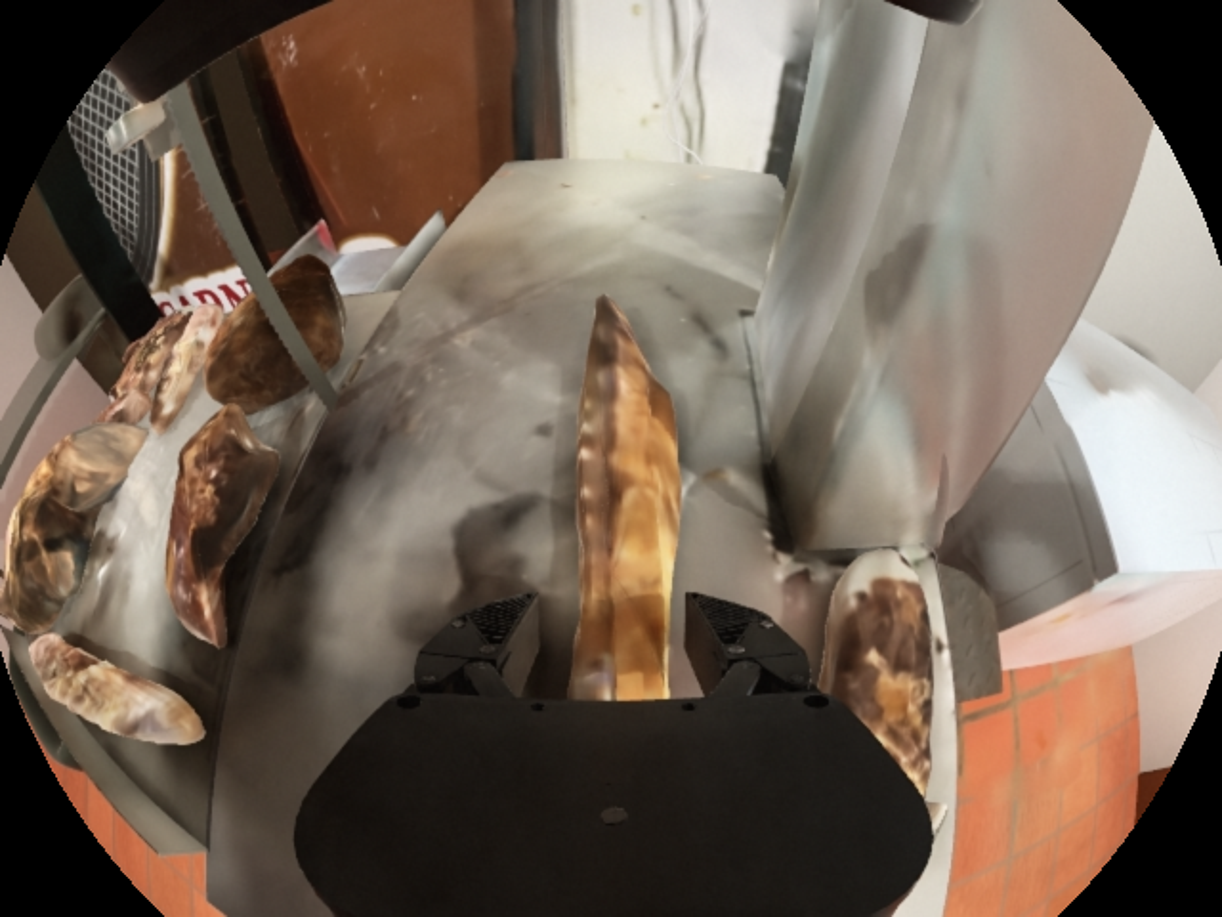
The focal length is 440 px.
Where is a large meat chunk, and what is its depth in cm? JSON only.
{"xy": [117, 442], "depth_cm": 24.0}
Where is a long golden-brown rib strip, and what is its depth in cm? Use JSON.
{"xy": [617, 509], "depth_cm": 20.2}
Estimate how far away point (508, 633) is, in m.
0.130
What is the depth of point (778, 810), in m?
0.036
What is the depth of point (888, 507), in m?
0.180
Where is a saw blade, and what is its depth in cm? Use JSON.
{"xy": [258, 276], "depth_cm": 18.2}
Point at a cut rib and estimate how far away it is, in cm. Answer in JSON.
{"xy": [180, 709], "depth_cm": 13.3}
